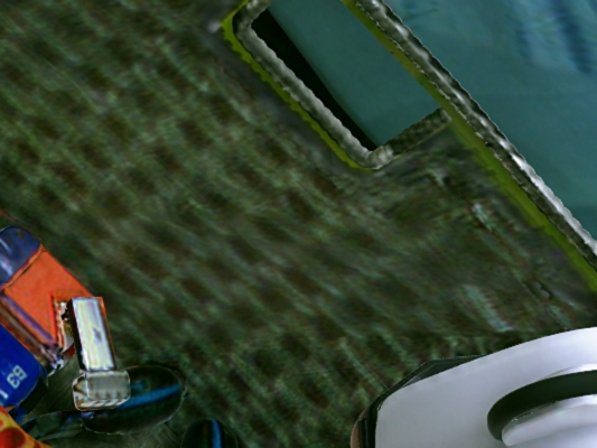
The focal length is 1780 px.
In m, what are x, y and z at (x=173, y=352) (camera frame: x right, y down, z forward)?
(-0.073, 0.075, 1.034)

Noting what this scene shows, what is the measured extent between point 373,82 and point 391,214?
29.5cm

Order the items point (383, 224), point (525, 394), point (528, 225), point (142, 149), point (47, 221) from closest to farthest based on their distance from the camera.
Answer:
point (525, 394)
point (528, 225)
point (383, 224)
point (142, 149)
point (47, 221)

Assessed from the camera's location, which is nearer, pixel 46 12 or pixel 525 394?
pixel 525 394

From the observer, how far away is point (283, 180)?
2.959 feet

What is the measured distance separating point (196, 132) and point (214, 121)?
0.055ft

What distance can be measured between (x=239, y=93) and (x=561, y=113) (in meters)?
0.237

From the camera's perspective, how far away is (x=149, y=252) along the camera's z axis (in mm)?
994

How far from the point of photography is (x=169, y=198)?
37.76 inches

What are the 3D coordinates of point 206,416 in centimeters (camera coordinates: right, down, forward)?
(-5.4, 11.4, 105.4)

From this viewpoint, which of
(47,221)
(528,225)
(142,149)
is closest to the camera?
(528,225)

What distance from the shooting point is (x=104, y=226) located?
3.286 feet

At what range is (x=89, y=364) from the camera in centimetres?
97.1

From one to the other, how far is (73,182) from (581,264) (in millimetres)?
313

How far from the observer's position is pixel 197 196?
3.103ft

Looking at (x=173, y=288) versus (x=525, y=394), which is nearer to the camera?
(x=525, y=394)

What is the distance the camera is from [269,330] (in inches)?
38.71

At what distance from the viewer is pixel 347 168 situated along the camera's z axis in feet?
2.863

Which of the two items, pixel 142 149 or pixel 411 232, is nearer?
pixel 411 232

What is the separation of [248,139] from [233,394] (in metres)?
0.195

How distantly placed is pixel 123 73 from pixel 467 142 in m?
0.200

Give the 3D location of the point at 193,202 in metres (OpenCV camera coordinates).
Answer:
(-0.056, -0.012, 0.950)

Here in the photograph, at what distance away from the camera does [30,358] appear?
0.973m
